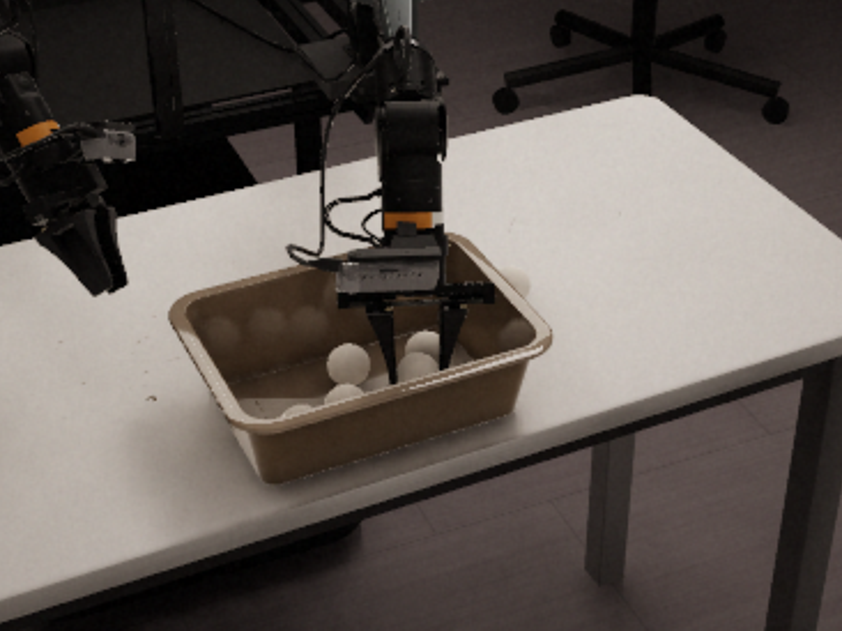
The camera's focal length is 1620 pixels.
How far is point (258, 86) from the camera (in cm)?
206.0
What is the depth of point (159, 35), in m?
1.886
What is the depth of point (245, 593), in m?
2.382
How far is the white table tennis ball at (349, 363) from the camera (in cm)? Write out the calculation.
Real span ≈ 4.1 cm
Endpoints: (326, 363), (370, 363)
Apparent span = 370 − 326 = 44 px
Depth = focal length × real span / apparent span = 1620 × 4.1 / 44 = 151.0 cm
